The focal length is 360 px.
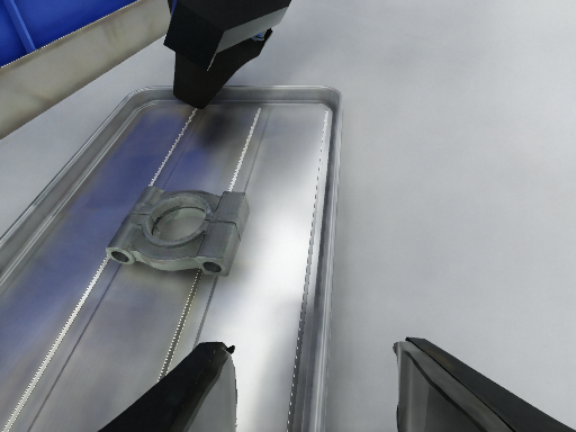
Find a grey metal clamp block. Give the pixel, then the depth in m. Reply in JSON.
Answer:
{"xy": [147, 221], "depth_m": 0.153}

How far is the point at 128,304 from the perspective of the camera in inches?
5.56

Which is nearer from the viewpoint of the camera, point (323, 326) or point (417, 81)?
point (323, 326)

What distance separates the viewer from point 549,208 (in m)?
0.164

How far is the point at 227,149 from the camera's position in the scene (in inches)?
8.22

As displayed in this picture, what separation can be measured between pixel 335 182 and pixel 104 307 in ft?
0.361

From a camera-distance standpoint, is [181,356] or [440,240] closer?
[181,356]

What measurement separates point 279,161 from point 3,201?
15.1 centimetres

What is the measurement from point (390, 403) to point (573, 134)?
0.606 ft

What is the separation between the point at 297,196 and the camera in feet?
0.581

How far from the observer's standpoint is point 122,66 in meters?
0.310

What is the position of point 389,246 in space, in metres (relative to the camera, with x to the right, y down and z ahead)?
(0.044, 0.013, 0.155)

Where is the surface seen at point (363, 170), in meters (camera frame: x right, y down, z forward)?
(0.040, -0.024, 0.192)

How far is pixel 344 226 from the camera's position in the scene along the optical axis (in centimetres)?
16.5

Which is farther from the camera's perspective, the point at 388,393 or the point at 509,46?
the point at 509,46

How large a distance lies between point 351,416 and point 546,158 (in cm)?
16.6

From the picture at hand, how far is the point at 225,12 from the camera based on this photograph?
14.6 cm

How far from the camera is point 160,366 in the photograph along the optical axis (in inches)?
4.86
